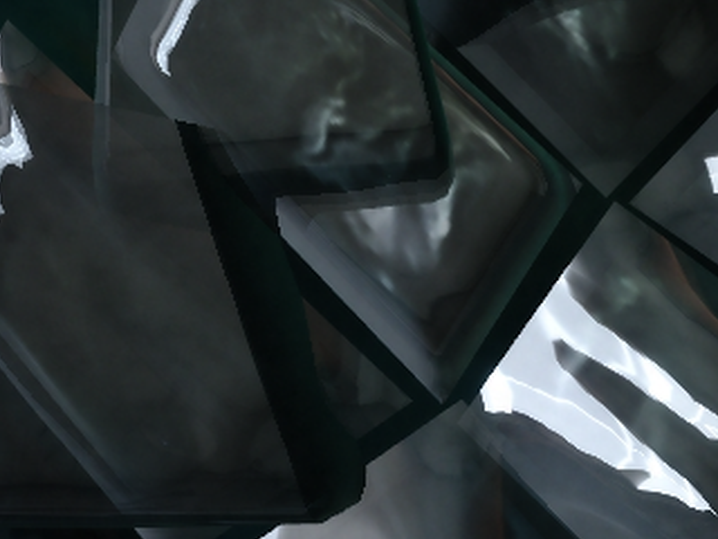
For this image, determine the depth of the surface at (283,243). Reply in plain English.
Answer:
The depth of the surface at (283,243) is 64.5 centimeters.
Depth of the surface at (371,454) from the viewer? Reply in plain English.
Answer:
The range from the camera to the surface at (371,454) is 67.3 centimeters.
Would the surface at (481,373) be more than 100 centimeters from the camera in this shot?
Answer:
No
What's the range from the camera to the surface at (665,234)? Reply in plain English.
Answer:
The camera is separated from the surface at (665,234) by 66.5 centimeters.
Could you estimate how far the surface at (371,432) is from the camera? Reply in plain English.
Answer:
From the viewpoint of this photo, the surface at (371,432) is 67.0 centimeters away.
From the camera's point of view, is the surface at (389,421) more than 37 centimeters away?
Answer:
Yes
